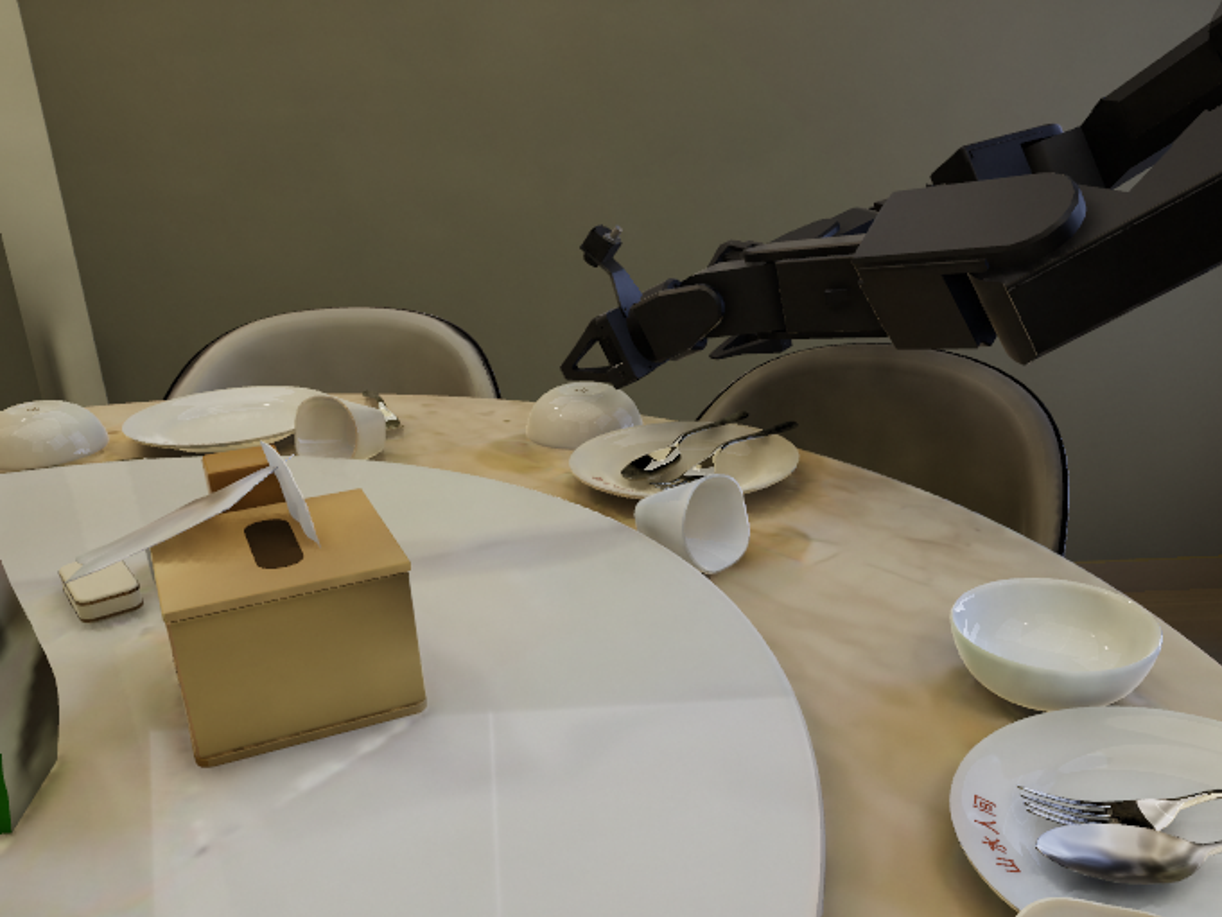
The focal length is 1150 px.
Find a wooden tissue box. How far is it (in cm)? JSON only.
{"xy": [296, 689], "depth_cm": 59.7}
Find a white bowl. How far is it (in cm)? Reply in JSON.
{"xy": [1084, 666], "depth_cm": 69.7}
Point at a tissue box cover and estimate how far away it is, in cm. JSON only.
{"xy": [262, 550], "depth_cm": 61.6}
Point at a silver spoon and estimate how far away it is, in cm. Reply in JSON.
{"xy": [1125, 844], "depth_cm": 53.3}
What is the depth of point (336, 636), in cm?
59.6
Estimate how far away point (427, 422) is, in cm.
120.7
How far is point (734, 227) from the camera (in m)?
2.18
